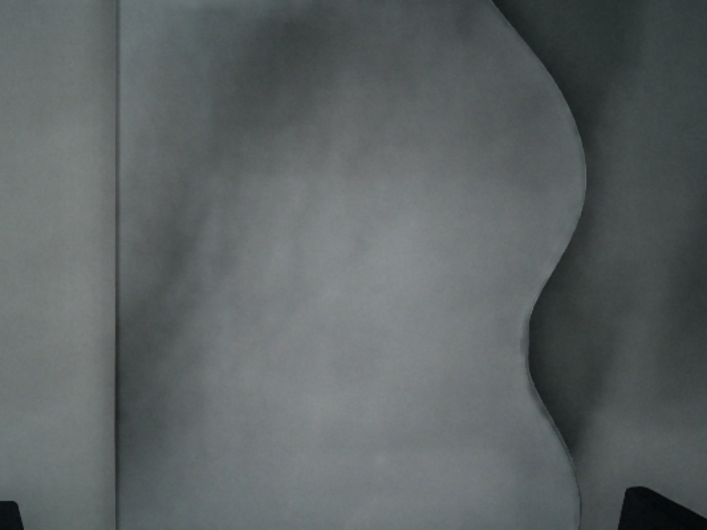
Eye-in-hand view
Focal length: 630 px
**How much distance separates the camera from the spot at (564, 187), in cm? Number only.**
10.8

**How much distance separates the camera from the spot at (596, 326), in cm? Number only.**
12.7

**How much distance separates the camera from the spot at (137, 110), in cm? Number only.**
10.6

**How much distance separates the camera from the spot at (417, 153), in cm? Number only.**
10.7

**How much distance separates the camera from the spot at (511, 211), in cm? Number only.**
10.8

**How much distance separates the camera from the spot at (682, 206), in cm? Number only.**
12.7

